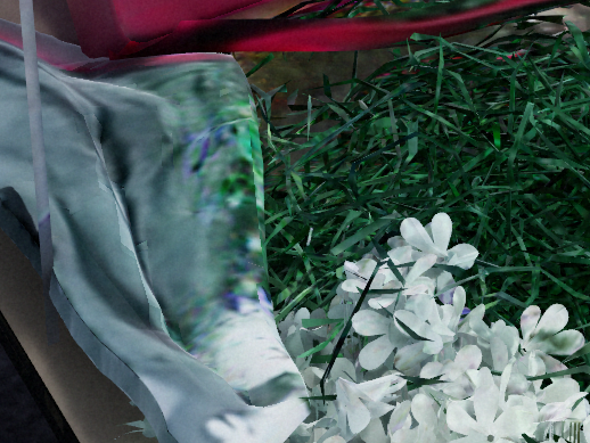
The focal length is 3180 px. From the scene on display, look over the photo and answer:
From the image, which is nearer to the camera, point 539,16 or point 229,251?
point 229,251

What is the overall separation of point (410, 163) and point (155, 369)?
20.3 centimetres

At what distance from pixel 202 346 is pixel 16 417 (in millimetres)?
1279

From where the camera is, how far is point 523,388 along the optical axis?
3.455 feet

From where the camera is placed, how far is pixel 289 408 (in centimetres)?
104.5

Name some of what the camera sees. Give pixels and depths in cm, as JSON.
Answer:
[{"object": "grey green cloth", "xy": [144, 231], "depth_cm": 118.5}]

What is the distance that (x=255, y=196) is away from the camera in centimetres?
118.6

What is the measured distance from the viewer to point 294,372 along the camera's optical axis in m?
1.07

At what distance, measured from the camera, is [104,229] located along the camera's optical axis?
1.17 meters

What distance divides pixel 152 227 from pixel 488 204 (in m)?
0.13

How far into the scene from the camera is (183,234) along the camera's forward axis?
3.846 ft

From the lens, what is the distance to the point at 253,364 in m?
1.08

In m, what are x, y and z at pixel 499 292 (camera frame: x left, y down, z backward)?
(-0.071, 0.025, -1.113)

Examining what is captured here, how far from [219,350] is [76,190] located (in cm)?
11.6

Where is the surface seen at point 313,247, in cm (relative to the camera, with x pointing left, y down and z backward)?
(-0.7, 1.0, -118.0)

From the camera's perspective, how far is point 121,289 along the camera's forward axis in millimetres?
1140
